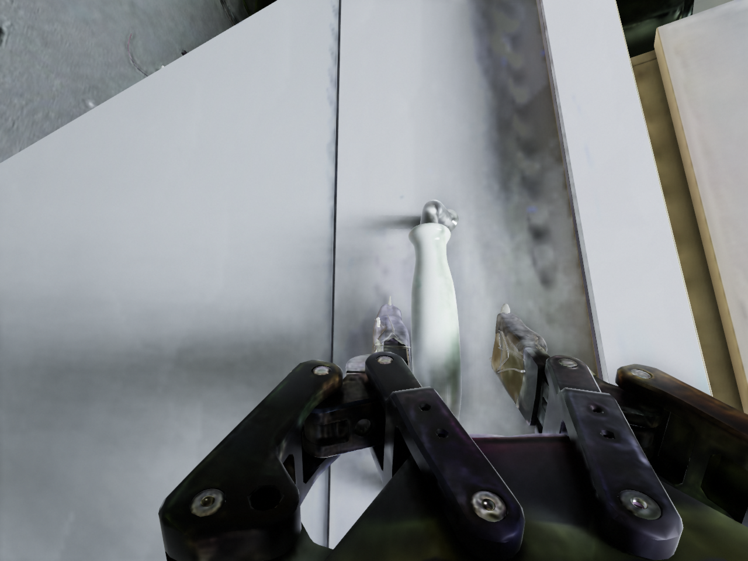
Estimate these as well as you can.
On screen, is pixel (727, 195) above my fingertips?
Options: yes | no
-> yes
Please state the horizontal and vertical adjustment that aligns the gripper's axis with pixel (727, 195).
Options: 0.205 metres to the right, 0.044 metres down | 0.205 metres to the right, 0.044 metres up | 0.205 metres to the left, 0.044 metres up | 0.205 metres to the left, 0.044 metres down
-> 0.205 metres to the right, 0.044 metres up
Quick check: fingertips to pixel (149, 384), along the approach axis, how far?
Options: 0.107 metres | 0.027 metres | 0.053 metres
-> 0.107 metres
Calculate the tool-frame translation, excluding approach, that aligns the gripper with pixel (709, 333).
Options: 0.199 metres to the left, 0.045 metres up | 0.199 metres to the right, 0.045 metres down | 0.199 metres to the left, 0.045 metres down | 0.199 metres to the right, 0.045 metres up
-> 0.199 metres to the right, 0.045 metres down
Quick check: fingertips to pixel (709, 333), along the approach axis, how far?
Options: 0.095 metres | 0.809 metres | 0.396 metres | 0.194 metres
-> 0.095 metres
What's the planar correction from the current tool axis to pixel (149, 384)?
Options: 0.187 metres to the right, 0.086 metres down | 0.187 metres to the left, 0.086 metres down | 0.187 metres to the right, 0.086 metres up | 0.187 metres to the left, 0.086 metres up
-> 0.187 metres to the left, 0.086 metres down
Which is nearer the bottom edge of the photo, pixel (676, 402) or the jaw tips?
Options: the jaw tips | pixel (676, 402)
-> pixel (676, 402)
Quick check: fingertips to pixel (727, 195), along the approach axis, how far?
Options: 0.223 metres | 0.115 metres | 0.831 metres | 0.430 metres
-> 0.115 metres
